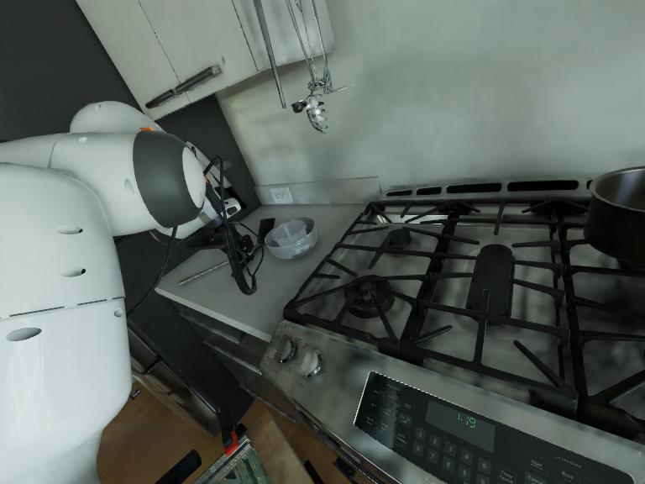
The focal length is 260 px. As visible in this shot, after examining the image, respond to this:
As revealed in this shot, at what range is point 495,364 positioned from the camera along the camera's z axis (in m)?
0.433

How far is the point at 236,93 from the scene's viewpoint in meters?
1.061

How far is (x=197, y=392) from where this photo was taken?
1.202m

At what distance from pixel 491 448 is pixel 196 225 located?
683 millimetres

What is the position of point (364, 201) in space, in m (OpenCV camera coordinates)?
(0.163, -0.159, 1.016)

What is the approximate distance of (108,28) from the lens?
75.3 cm

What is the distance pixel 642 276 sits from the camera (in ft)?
1.340

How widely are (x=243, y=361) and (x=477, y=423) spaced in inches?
27.74

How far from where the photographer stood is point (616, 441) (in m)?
0.278

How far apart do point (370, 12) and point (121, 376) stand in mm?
890

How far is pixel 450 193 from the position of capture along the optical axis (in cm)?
77.0

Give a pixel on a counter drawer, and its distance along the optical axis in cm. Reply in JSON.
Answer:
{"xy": [248, 360], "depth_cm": 93.6}

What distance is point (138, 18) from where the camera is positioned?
670 millimetres

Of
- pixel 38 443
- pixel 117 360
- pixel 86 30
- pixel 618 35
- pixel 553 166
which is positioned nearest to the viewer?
pixel 38 443

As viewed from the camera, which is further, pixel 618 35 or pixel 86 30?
pixel 86 30

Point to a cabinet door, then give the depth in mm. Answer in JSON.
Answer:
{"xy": [213, 40], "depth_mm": 591}

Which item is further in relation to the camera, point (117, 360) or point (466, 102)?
point (466, 102)

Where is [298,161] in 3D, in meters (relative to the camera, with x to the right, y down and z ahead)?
(-0.101, -0.339, 1.098)

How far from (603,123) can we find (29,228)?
3.076ft
